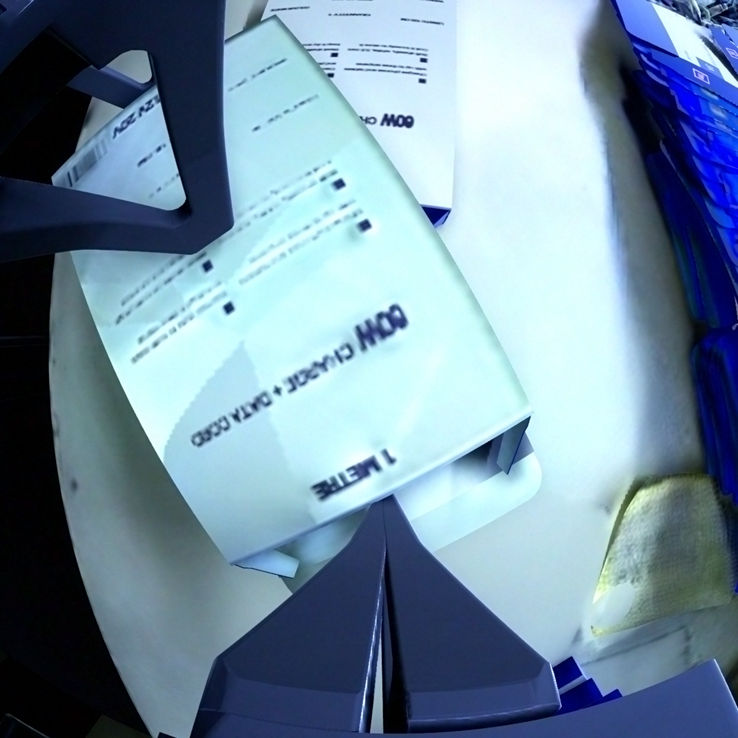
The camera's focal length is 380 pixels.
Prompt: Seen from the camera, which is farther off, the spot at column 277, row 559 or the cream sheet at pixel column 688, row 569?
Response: The cream sheet at pixel column 688, row 569

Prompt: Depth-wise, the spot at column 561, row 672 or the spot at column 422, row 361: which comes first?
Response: The spot at column 422, row 361

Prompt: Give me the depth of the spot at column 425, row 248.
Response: Around 0.091 metres

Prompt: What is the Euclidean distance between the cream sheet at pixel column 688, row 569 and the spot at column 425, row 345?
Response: Around 0.257 metres

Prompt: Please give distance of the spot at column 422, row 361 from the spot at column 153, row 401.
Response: Around 0.076 metres

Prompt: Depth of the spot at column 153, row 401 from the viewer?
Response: Around 0.097 metres

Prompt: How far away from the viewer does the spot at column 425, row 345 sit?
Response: Around 0.093 metres

